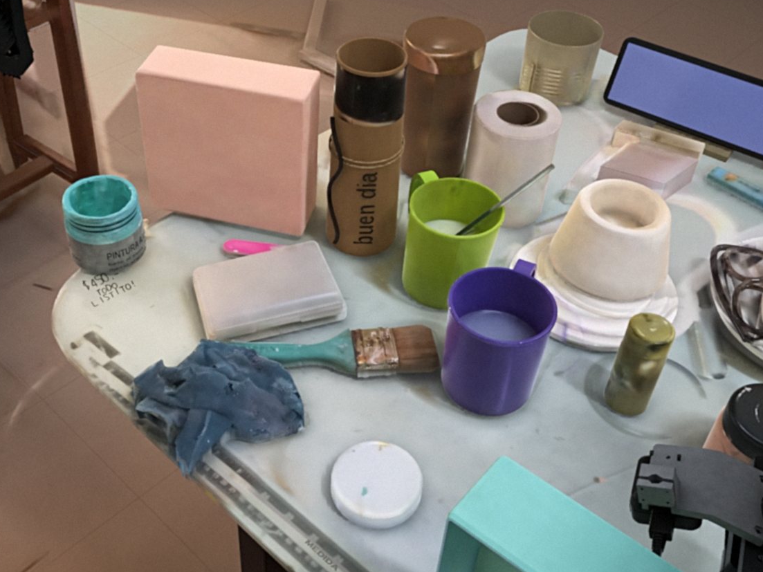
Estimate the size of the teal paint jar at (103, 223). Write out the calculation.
Physical span ≈ 9.2 cm
Opposite edges: (94, 176), (113, 271)
Span in the image = √((113 − 94)² + (271 − 176)²) = 97 px
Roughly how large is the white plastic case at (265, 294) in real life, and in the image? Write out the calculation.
Physical span ≈ 12.4 cm
Opposite edges: (200, 310), (334, 278)
Span in the image = √((334 − 200)² + (310 − 278)²) = 138 px
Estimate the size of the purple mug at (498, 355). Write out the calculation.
Physical span ≈ 12.2 cm
Opposite edges: (493, 416), (506, 267)
Span in the image = √((506 − 493)² + (416 − 267)²) = 150 px
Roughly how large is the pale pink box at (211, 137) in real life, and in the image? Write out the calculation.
Physical span ≈ 16.9 cm
Opposite edges: (141, 126), (317, 155)
Span in the image = √((317 − 141)² + (155 − 126)²) = 178 px
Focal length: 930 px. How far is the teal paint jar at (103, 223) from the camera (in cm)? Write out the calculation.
Distance = focal length × physical span / span in the image = 930 × 9.2 / 97 = 88.2 cm
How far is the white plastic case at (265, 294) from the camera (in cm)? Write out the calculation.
Distance = focal length × physical span / span in the image = 930 × 12.4 / 138 = 83.6 cm
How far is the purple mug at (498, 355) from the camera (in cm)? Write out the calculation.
Distance = focal length × physical span / span in the image = 930 × 12.2 / 150 = 75.6 cm
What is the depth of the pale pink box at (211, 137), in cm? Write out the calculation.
Distance = focal length × physical span / span in the image = 930 × 16.9 / 178 = 88.3 cm
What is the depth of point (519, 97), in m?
0.924
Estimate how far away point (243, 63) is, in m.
0.857
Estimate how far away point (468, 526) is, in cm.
50.0
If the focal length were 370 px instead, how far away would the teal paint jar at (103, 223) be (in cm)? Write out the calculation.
Distance = focal length × physical span / span in the image = 370 × 9.2 / 97 = 35.1 cm
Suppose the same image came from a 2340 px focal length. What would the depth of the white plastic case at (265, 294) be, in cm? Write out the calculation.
Distance = focal length × physical span / span in the image = 2340 × 12.4 / 138 = 210.3 cm
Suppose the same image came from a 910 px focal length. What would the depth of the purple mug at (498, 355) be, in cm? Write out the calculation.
Distance = focal length × physical span / span in the image = 910 × 12.2 / 150 = 74.0 cm
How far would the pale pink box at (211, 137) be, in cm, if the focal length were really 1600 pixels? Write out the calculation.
Distance = focal length × physical span / span in the image = 1600 × 16.9 / 178 = 151.9 cm
